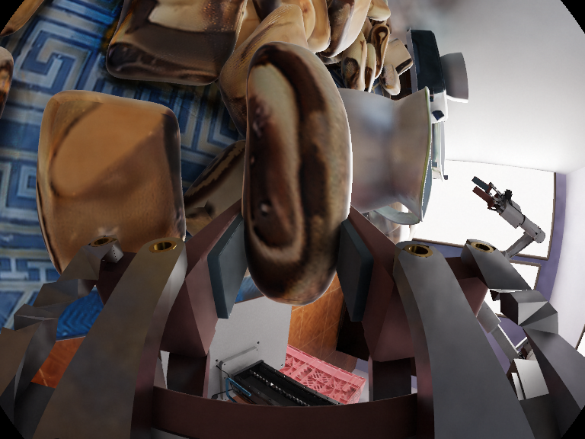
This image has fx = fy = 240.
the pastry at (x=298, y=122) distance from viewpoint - 70 millimetres
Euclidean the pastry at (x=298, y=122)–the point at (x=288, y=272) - 47 millimetres
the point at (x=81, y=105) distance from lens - 76 millimetres
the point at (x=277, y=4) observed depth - 165 millimetres
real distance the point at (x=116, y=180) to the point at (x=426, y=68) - 886 millimetres
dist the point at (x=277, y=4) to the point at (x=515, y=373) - 773 millimetres
